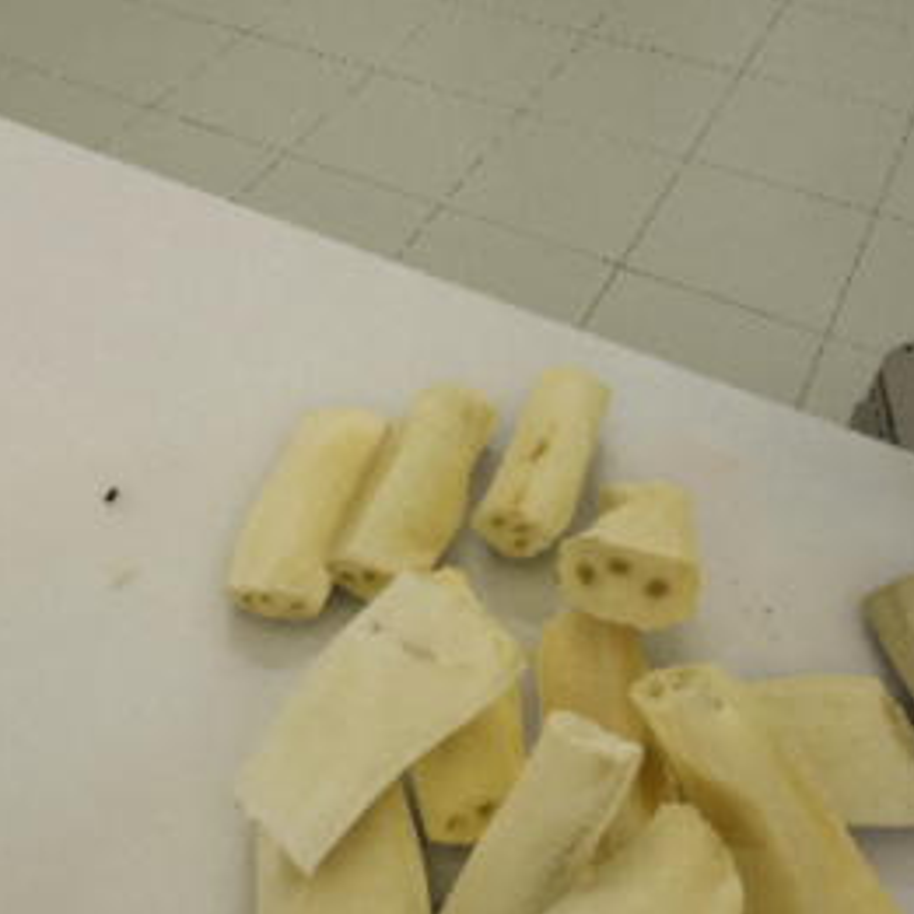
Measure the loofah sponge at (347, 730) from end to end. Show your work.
Real size ≈ 14.8 cm
Edge pixels: (254, 819), (483, 603)
Size in pixels = sqrt((483 - 254)^2 + (819 - 603)^2) = 315 px
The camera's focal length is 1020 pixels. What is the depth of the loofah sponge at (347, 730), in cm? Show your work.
Depth = focal length * real size / size in pixels = 1020 * 14.8 / 315 = 47.9 cm
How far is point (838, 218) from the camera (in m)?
2.125
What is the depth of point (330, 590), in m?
0.650
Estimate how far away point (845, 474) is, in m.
0.698
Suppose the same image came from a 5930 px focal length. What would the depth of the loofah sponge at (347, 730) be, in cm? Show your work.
Depth = focal length * real size / size in pixels = 5930 * 14.8 / 315 = 278.6 cm
